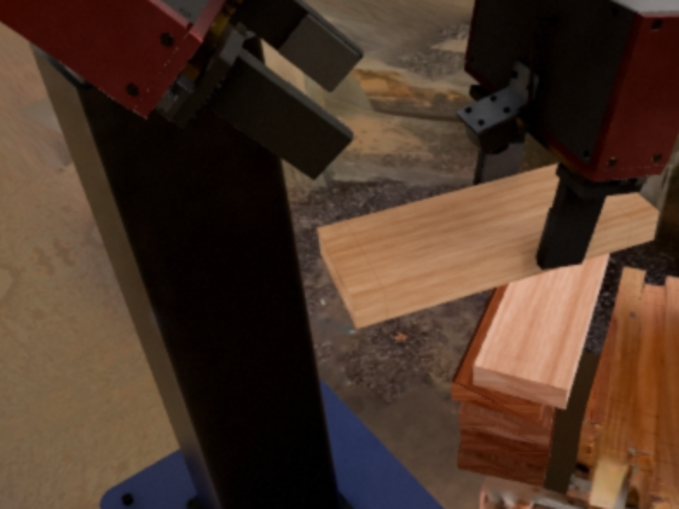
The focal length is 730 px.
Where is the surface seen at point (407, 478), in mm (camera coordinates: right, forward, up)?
(107, 1139, -350)

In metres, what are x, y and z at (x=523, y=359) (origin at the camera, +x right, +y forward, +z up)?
(0.148, 0.581, -0.084)

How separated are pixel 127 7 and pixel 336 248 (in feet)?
0.710

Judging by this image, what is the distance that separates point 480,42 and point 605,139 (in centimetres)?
13.2

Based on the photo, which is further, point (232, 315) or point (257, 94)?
point (232, 315)

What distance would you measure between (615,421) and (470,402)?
0.377 ft

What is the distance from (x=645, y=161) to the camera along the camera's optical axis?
1.184 feet

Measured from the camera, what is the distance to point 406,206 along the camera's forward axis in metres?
0.472

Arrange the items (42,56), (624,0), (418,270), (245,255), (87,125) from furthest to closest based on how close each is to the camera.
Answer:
(245,255) > (42,56) > (87,125) > (418,270) > (624,0)

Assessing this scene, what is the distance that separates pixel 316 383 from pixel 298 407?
0.119 ft

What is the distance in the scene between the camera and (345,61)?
1.272 ft

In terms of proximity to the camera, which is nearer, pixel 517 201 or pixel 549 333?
pixel 517 201

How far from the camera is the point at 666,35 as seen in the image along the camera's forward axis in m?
0.320

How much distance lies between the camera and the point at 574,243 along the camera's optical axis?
420 mm

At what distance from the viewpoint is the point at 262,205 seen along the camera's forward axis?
711mm

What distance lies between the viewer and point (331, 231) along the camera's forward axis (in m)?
0.460

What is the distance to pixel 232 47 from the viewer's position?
0.286m

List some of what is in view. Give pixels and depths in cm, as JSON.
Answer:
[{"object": "light wooden block", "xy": [426, 255], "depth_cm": 43.2}]
